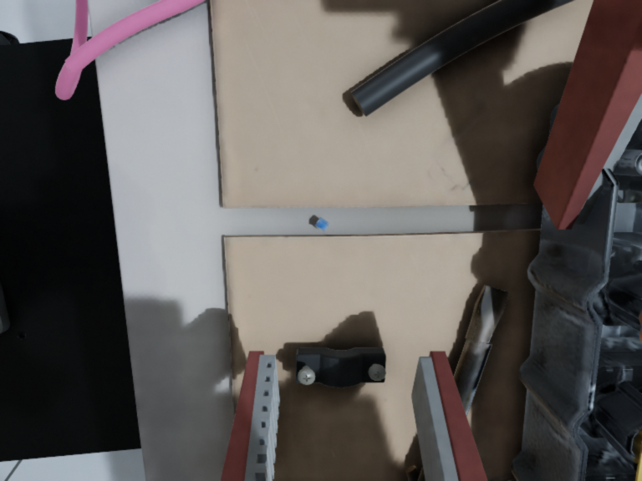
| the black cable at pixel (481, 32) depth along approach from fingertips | 6.0cm |
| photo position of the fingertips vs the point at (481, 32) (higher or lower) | lower |
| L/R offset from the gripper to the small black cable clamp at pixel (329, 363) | left by 0.4cm |
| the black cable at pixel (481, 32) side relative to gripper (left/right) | right |
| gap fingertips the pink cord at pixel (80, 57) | 11.4cm |
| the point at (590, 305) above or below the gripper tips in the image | above |
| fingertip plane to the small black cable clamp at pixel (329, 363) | 1.1cm |
